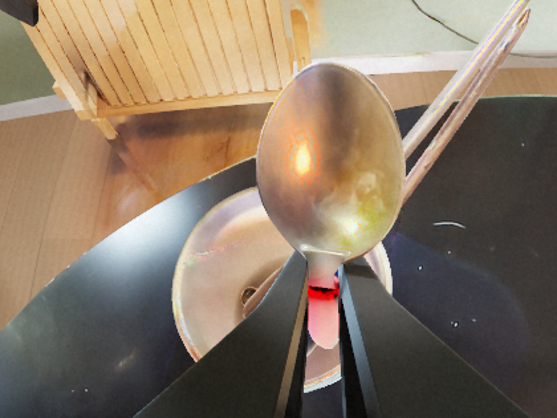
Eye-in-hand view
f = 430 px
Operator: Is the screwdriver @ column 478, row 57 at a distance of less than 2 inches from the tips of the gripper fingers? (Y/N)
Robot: N
